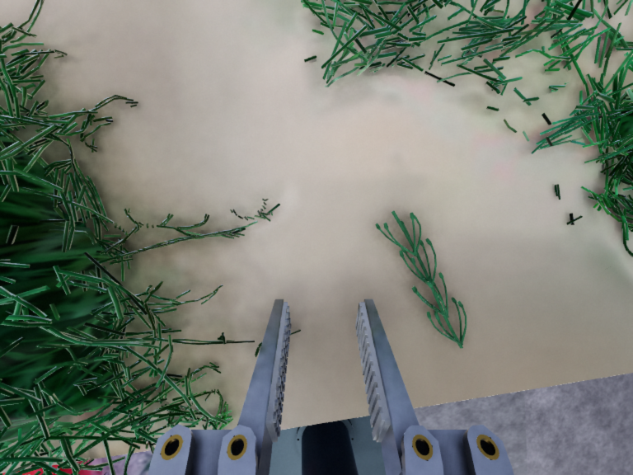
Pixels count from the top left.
<question>When you look at this picture and think about how far things are from the camera, which would you say is nearer, point [536, 218] or point [115, 236]?</question>
<answer>Of point [536, 218] and point [115, 236], the shallower in depth is point [115, 236].</answer>
<question>dist the green plant stem at [455, 339] to point [541, 394]?</question>
<answer>As the crow flies, the green plant stem at [455, 339] to point [541, 394] is 1.493 m.</answer>
<question>Would you say point [329, 127] lies more than 0.26 m from where the camera is? (Y/N)</question>
<answer>N</answer>
<question>Please verify whether the lens is less than 0.3 m from the green plant stem at [455, 339]. (Y/N)</question>
<answer>Y</answer>
